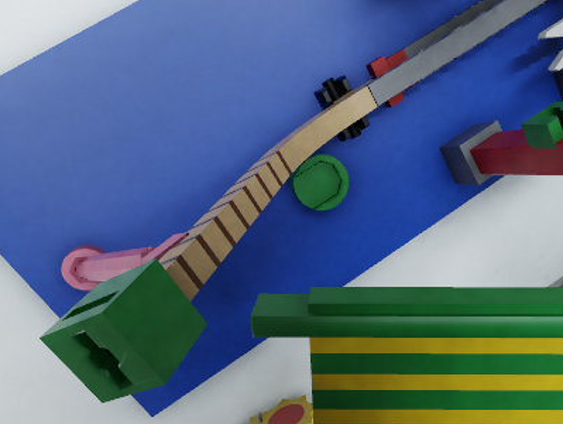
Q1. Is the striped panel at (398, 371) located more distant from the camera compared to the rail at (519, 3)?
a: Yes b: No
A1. b

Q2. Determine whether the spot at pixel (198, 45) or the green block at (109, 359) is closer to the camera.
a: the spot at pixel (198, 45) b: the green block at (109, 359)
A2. b

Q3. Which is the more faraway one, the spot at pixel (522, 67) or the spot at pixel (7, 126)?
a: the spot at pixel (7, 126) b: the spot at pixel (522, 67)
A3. b

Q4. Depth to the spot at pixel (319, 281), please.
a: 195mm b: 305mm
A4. b

